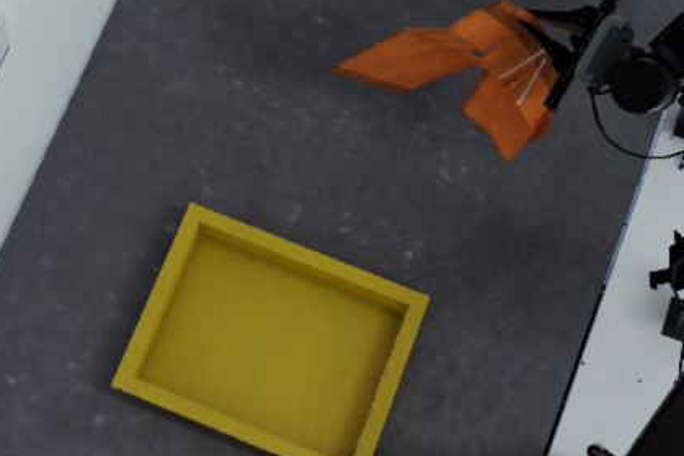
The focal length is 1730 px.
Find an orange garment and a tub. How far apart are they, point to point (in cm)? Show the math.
Orange garment: at (518, 125), depth ≈ 230.9 cm
Tub: at (299, 363), depth ≈ 239.3 cm
Offset in the image plane ≈ 44.0 cm
Depth offset = 239.3 − 230.9 = 8.4 cm
Straight-line distance = √(offset in the image plane² + depth offset²) = √(44.0² + 8.4²) = 44.8 cm
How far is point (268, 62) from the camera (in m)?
2.594
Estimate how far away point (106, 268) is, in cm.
245.4
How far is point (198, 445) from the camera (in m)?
2.348
